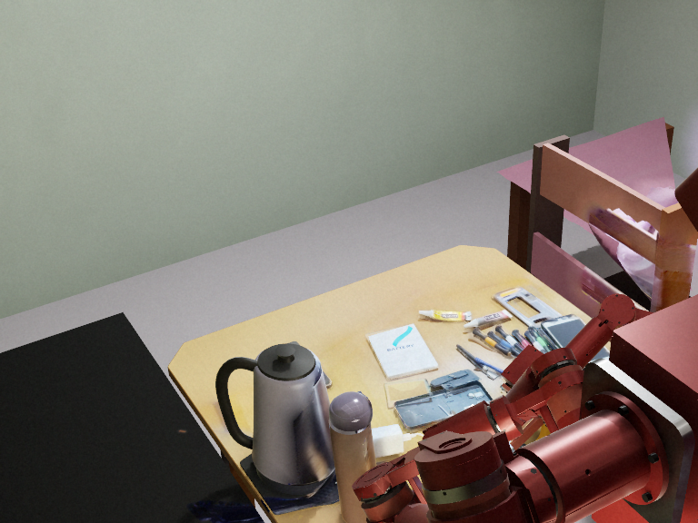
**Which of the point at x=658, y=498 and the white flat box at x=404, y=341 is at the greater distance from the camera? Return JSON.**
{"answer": "white flat box at x=404, y=341"}

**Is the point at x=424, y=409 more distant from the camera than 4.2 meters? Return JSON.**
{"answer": false}

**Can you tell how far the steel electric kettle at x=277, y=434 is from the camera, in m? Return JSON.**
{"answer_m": 1.62}

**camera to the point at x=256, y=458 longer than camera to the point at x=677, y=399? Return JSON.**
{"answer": true}

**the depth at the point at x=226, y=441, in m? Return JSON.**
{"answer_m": 1.80}

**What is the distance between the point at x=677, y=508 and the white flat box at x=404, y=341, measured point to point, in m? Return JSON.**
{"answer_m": 0.94}

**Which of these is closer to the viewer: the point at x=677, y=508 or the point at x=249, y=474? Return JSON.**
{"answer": "point at x=677, y=508"}

